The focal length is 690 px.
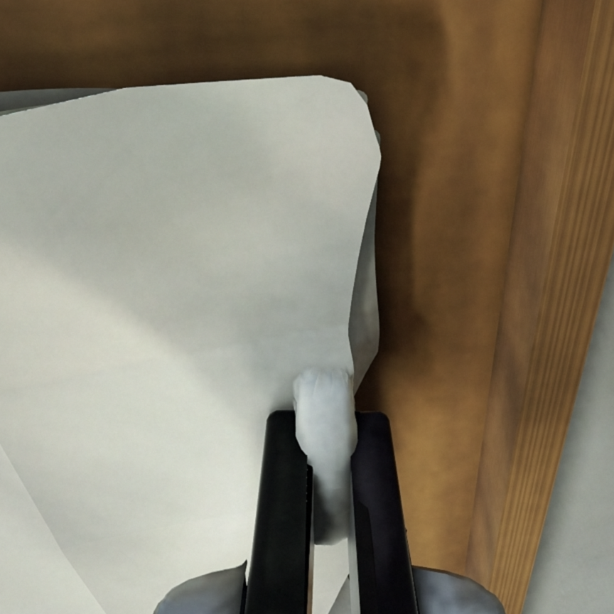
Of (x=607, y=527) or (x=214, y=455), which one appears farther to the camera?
(x=607, y=527)

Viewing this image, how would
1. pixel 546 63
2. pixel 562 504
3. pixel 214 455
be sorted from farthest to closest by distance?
pixel 562 504 → pixel 214 455 → pixel 546 63

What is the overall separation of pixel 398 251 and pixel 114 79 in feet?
0.16

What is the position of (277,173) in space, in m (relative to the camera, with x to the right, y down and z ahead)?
(-0.003, -0.015, 0.078)

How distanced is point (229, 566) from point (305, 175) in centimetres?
8.9

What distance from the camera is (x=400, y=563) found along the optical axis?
87 mm

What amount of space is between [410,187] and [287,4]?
0.101 feet

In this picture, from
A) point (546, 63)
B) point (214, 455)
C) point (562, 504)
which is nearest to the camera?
point (546, 63)

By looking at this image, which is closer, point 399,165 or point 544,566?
point 399,165

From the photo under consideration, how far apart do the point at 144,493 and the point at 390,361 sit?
47 mm

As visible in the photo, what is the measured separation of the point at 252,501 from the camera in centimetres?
12.1

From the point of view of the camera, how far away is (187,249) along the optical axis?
0.08 meters

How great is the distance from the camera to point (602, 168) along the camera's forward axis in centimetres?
7.9

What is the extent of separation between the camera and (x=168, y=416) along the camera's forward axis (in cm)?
10.5

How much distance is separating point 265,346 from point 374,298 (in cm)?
1.7

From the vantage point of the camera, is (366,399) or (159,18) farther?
(366,399)

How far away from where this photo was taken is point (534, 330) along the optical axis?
96 millimetres

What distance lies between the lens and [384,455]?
99 millimetres

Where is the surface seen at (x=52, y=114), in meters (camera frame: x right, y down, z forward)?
(-0.024, -0.019, 0.066)

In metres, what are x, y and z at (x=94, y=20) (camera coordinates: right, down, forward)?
(-0.026, -0.035, 0.085)

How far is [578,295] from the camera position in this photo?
9.1 cm

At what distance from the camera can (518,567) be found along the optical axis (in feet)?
0.44

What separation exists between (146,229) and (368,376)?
59 millimetres
